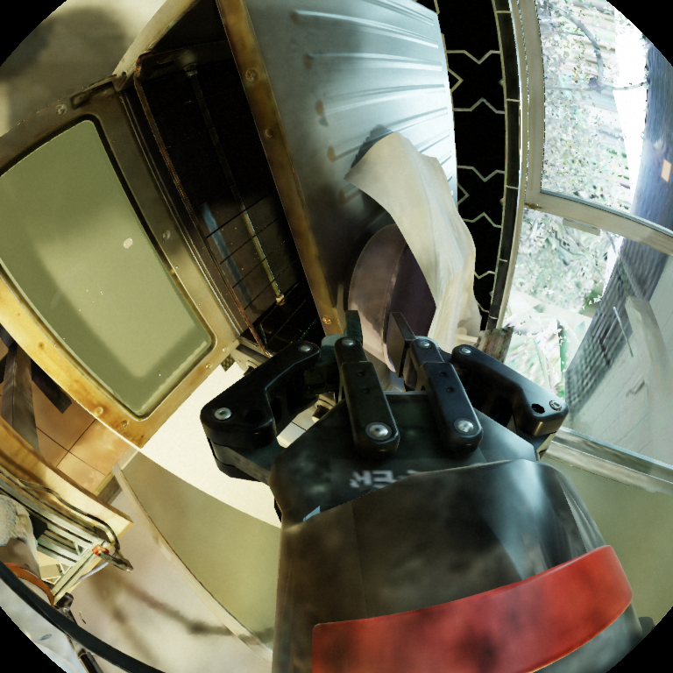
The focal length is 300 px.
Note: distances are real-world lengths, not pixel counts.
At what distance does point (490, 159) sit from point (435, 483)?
542mm

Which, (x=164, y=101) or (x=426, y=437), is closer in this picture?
(x=426, y=437)

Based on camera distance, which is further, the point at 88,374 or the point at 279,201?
the point at 279,201

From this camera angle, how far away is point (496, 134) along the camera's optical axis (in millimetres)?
359

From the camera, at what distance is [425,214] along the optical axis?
5.90 inches

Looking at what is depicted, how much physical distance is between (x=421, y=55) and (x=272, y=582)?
4.060ft

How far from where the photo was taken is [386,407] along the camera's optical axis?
0.08 metres

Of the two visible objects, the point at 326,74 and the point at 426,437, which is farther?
the point at 326,74

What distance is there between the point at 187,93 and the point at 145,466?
146.5 centimetres

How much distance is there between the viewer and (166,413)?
0.31m

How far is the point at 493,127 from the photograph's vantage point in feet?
1.16

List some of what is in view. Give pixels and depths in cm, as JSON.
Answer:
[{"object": "white cloth", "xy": [426, 211], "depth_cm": 15.1}]

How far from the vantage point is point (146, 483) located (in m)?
1.05

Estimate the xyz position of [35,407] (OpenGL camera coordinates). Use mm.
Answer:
(-1235, -293, -744)

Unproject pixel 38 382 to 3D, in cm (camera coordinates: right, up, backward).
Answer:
(-108.7, -16.8, -68.2)

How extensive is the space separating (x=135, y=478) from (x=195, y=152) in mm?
1446

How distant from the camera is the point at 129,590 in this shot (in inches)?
26.99

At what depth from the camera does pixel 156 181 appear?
21.8cm
